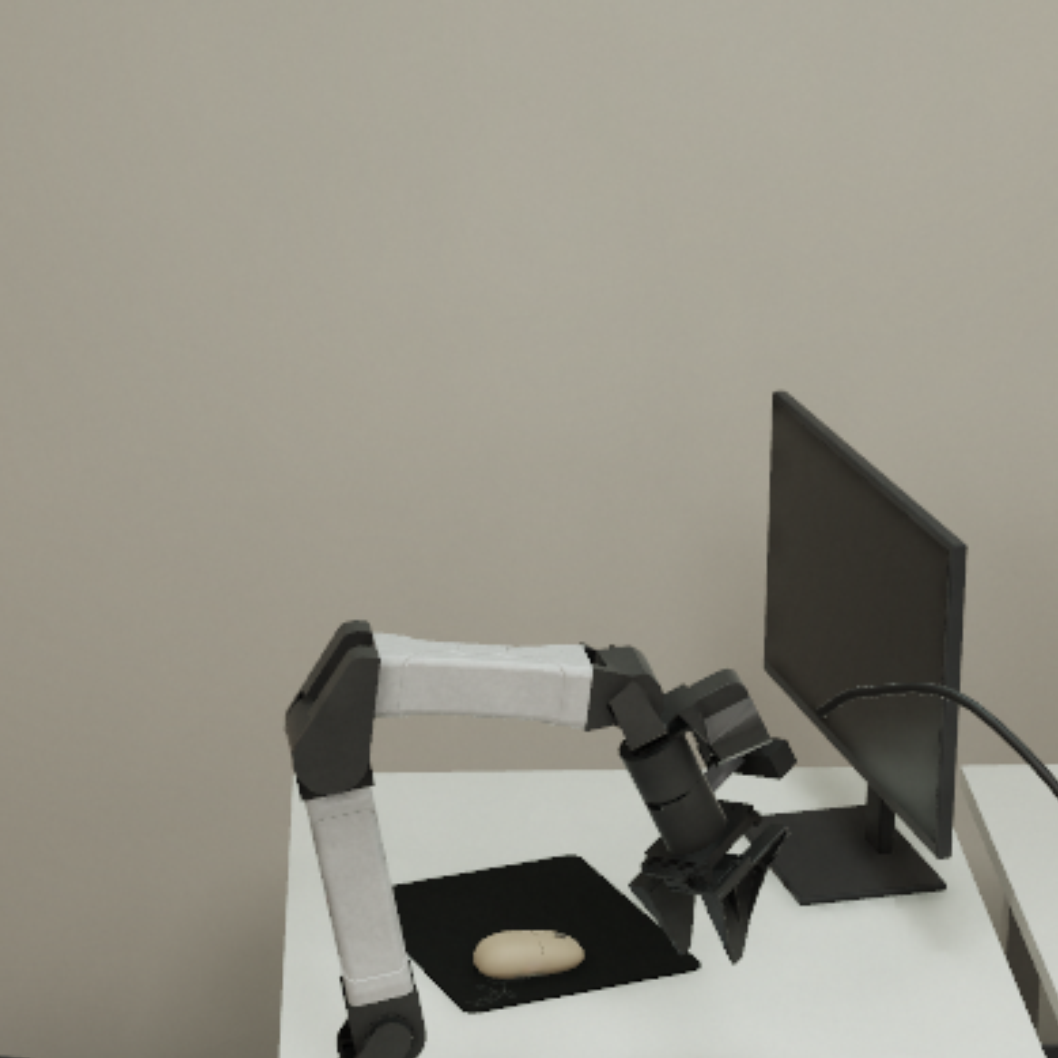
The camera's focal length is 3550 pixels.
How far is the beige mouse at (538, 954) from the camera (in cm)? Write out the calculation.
Actual size ≈ 10.7 cm
Endpoints: (473, 954), (584, 954)
Apparent size = 584 - 473 = 111 px
Distance from the camera = focal length * actual size / apparent size = 3550 * 10.7 / 111 = 342.2 cm
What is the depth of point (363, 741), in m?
2.910
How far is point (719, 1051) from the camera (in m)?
3.260
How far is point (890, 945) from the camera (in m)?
3.493
